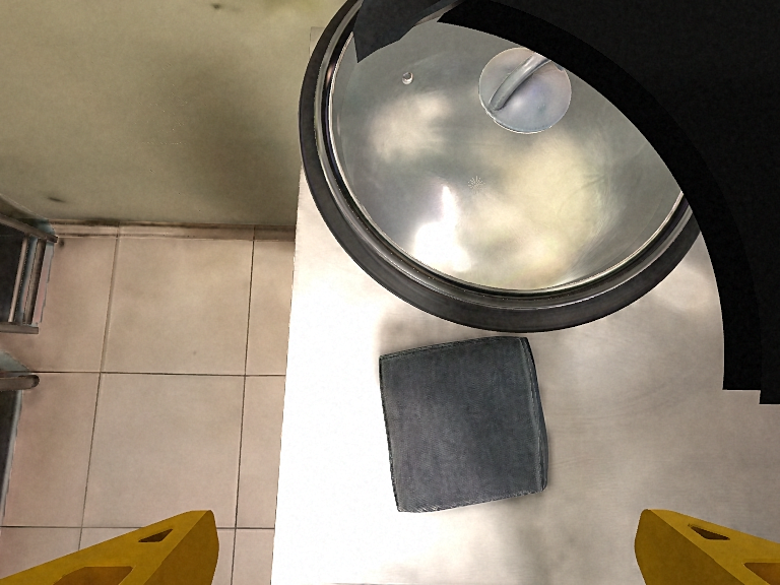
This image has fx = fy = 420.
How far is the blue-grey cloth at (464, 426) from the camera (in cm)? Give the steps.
Physical size: about 14.3 cm
Endpoints: (452, 342), (476, 503)
Size in the image = sqrt((476 - 452)^2 + (503 - 342)^2) = 163 px
Depth = focal length * physical size / size in the image = 420 * 14.3 / 163 = 36.8 cm
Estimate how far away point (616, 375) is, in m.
0.398
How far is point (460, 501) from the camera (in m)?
0.367
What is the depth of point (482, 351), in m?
0.390
